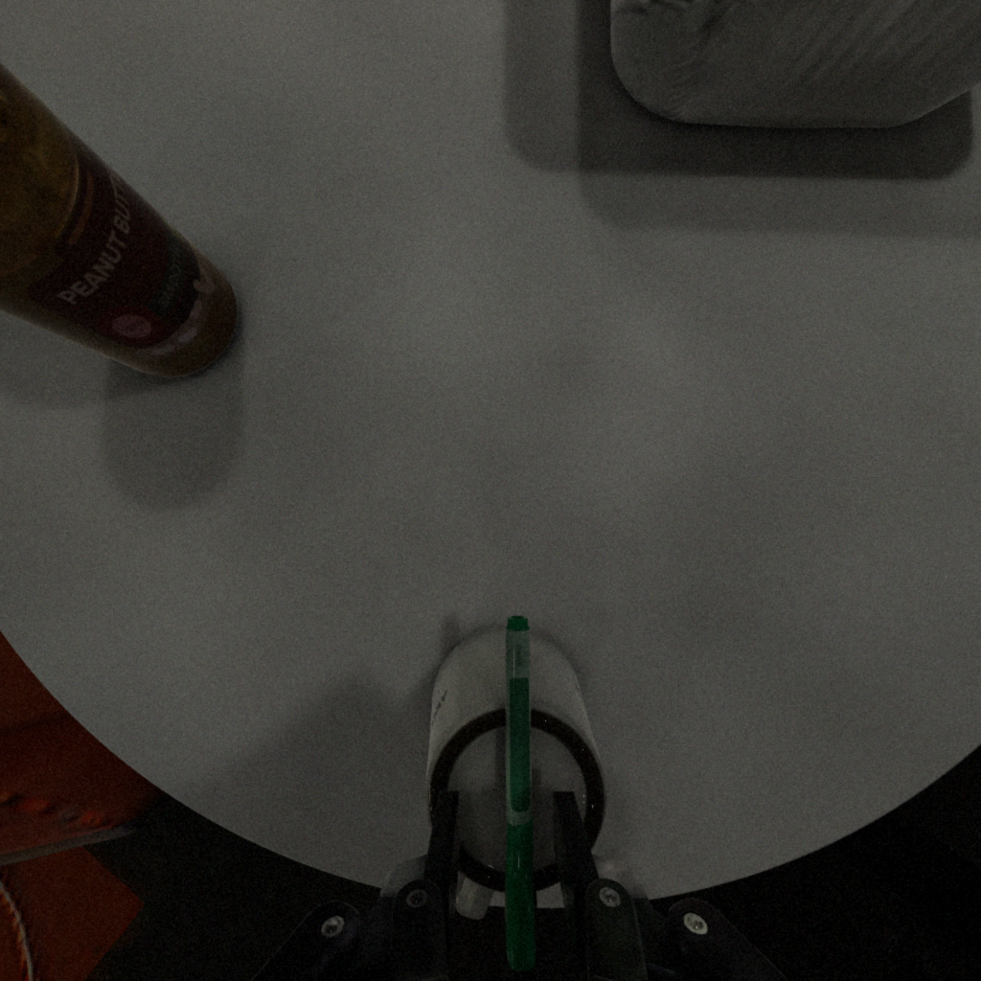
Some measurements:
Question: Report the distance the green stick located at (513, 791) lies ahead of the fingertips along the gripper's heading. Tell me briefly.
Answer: It's 8 millimeters.

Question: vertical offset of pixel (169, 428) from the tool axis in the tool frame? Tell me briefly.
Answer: It's 170 millimeters up in the gripper's frame.

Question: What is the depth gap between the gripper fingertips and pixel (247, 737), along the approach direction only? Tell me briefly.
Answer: Approximately 109 millimeters.

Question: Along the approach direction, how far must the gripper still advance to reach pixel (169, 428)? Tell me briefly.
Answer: Still 107 millimeters.

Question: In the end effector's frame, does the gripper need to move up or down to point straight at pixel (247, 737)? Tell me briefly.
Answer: It's down in the gripper's frame.

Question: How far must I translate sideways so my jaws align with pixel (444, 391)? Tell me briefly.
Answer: It's 37 millimeters left.

